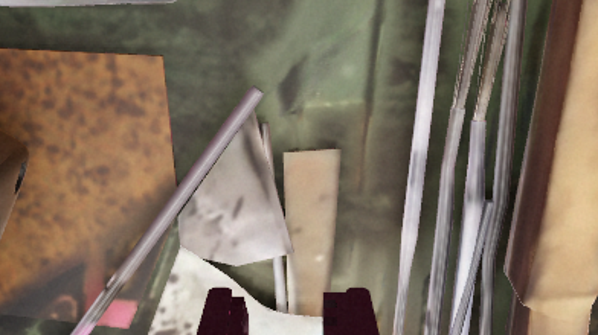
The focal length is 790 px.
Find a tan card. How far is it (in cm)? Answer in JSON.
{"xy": [311, 282], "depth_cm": 26.0}
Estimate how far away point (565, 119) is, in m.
0.22
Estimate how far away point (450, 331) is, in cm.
26.3
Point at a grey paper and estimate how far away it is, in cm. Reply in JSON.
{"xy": [244, 204], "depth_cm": 25.1}
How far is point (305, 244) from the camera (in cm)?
25.6
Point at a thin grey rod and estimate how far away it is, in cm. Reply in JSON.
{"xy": [420, 128], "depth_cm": 24.2}
